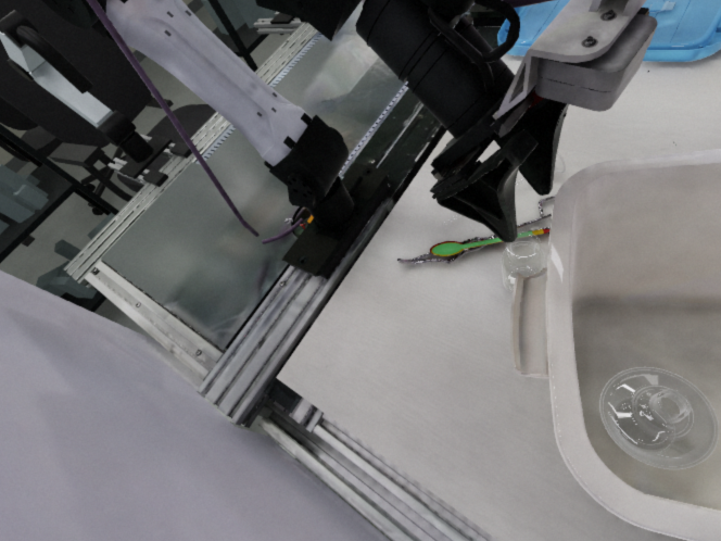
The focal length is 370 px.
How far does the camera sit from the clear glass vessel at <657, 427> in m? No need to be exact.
0.26
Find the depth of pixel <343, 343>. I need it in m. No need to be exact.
0.47
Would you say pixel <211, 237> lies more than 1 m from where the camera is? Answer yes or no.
No.
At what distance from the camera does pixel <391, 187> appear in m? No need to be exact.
0.58
